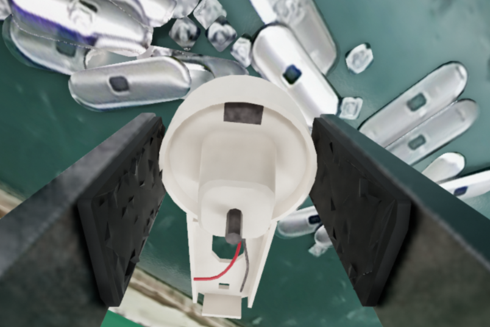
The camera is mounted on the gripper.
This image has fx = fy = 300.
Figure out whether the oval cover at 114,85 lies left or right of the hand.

To grasp the oval cover at 114,85, the jaws have to slide left.

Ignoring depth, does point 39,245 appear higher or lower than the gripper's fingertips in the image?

Point 39,245 is lower in the image.

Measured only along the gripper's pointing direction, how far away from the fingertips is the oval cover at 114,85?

To be level with the oval cover at 114,85, the gripper must still advance 48 millimeters.

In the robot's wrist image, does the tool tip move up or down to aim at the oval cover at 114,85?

In the wrist camera image, pointing straight at the oval cover at 114,85 requires the gripper to move up.

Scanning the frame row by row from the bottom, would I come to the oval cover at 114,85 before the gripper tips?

No.

